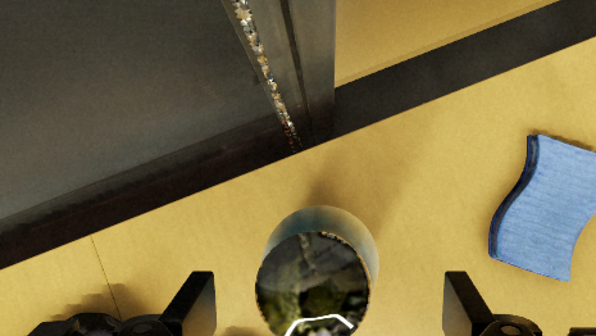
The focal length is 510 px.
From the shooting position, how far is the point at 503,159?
0.429 metres

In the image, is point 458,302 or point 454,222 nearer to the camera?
point 458,302

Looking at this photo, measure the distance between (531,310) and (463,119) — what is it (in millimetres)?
171

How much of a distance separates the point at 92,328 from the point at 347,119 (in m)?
0.854

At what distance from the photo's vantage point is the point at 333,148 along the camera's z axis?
44.0 cm

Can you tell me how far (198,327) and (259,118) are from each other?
36.0 cm

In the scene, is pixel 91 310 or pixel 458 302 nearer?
pixel 458 302

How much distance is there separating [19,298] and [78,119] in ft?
0.650

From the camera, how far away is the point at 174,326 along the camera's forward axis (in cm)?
13.8

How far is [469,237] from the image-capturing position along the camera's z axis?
1.388 ft

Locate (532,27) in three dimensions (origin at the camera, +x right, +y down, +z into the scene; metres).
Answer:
(0.540, -0.322, 1.158)

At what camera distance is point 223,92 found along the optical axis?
0.389m

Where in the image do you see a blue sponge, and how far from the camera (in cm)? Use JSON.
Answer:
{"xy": [560, 210], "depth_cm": 39.8}

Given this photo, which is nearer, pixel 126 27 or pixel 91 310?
pixel 126 27

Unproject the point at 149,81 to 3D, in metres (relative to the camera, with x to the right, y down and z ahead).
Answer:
(-0.088, -0.052, 0.318)

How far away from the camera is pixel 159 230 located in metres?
0.441

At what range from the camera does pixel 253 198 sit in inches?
17.29

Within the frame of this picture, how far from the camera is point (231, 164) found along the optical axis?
26.66 inches
